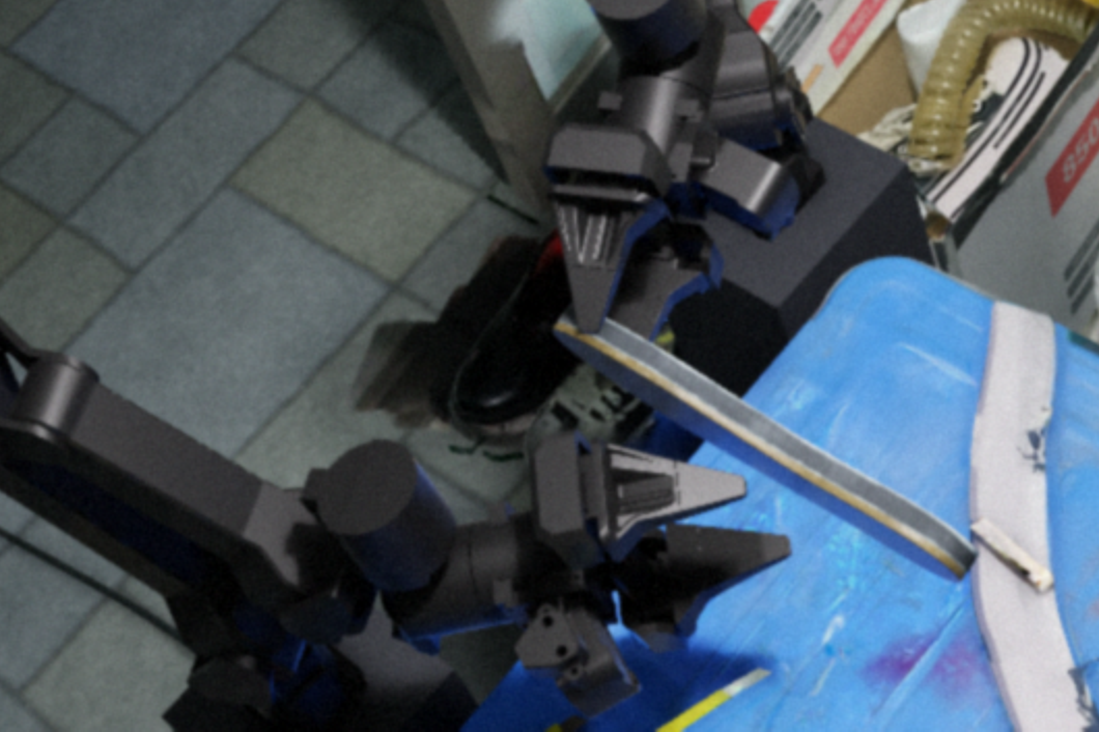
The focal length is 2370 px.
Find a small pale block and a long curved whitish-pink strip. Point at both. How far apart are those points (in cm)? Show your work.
Small pale block: at (990, 538), depth ≈ 138.6 cm
Long curved whitish-pink strip: at (998, 477), depth ≈ 142.0 cm
Difference across the image ≈ 3.4 cm
Depth difference = 142.0 − 138.6 = 3.4 cm
Total distance = √(difference across the image² + depth difference²) = √(3.4² + 3.4²) = 4.8 cm
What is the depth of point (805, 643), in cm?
141.1
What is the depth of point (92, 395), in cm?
125.1
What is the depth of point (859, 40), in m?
2.050
